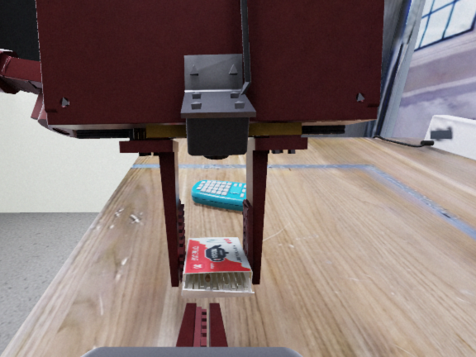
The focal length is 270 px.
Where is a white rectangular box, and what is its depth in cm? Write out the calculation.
Location: (456, 133)
Edges: (466, 157), (473, 120)
Size in the image = sqrt((473 - 466)**2 + (157 - 120)**2) = 38 px
Physical size ~ 8.0 cm
Distance from the camera = focal length * physical size / size in the image = 270 * 8.0 / 38 = 56.8 cm
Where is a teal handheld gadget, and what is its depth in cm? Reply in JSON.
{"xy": [228, 190], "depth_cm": 38.6}
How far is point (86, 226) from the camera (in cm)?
186.8
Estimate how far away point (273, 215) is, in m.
0.359
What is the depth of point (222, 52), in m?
0.125
